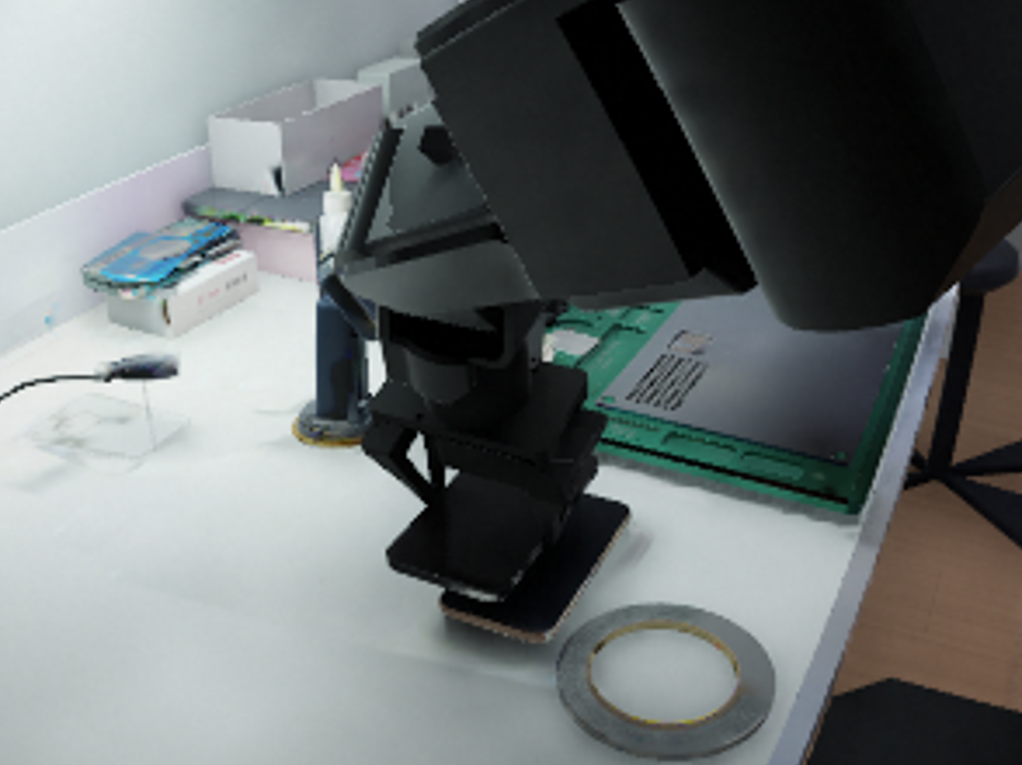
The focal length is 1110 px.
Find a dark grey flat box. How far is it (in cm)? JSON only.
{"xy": [217, 199], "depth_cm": 110.0}
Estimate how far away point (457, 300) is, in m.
0.44
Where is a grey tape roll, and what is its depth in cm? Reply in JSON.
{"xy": [749, 697], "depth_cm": 52.6}
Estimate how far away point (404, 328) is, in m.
0.55
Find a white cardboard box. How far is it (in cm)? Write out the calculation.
Location: (213, 283)
Endpoints: (118, 325), (256, 278)
Size in pixels = √((256 - 118)² + (325 - 278)²) = 146 px
Physical size ≈ 13.7 cm
Distance = focal length · physical size / size in pixels = 1110 · 13.7 / 146 = 104.2 cm
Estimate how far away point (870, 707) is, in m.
1.16
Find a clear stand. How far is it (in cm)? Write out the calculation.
Location: (144, 425)
Endpoints: (32, 440), (181, 413)
Size in pixels = √((181 - 32)² + (440 - 413)²) = 151 px
Physical size ≈ 11.7 cm
Distance = focal length · physical size / size in pixels = 1110 · 11.7 / 151 = 86.0 cm
